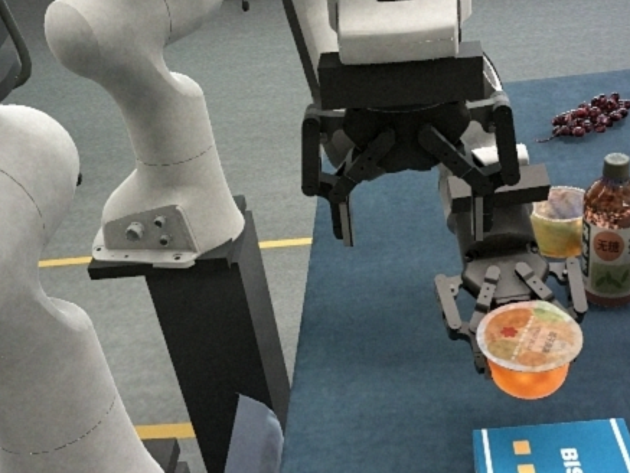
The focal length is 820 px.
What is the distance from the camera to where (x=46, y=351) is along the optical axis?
0.624 m

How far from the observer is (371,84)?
1.482ft

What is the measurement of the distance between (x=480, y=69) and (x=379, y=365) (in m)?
0.539

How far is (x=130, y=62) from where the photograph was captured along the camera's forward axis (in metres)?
0.980

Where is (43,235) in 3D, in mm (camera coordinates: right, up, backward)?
(-204, 1, -616)

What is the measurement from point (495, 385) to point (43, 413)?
465 mm

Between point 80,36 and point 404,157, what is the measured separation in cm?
53.5

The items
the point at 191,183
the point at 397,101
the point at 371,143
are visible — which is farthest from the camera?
the point at 191,183

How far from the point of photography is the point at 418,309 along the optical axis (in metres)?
1.001

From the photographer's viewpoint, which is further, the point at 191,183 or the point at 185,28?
the point at 191,183

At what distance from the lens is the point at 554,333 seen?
2.324 ft

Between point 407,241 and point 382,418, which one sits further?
point 407,241

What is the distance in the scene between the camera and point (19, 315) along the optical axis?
0.579 m

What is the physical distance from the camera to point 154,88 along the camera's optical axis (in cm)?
102.1

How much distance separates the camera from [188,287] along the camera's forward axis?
1.181m

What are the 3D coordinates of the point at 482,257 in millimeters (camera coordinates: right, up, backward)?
(161, -20, -784)

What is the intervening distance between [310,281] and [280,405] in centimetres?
36.2
